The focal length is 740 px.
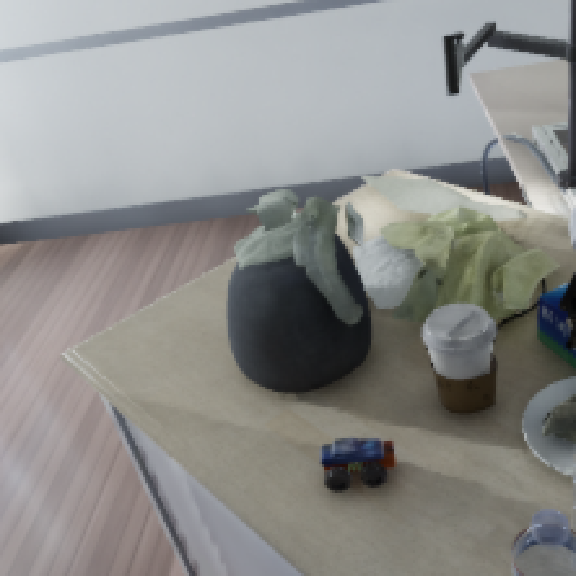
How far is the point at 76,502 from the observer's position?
2275 mm

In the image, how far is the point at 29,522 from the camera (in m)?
2.245

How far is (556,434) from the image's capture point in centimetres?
85.4

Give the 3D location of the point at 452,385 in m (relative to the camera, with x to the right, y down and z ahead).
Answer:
(0.208, 0.122, 0.909)

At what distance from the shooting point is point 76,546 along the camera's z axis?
2.125m

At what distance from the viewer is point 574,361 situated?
95.7cm

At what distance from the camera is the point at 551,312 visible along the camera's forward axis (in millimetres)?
972

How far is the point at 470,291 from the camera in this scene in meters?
1.066

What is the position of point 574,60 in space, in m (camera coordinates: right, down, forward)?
(0.556, -0.435, 1.418)

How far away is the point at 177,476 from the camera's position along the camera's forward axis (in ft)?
3.994

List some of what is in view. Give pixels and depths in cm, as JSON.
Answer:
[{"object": "green cloth", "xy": [491, 284], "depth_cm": 109.6}]
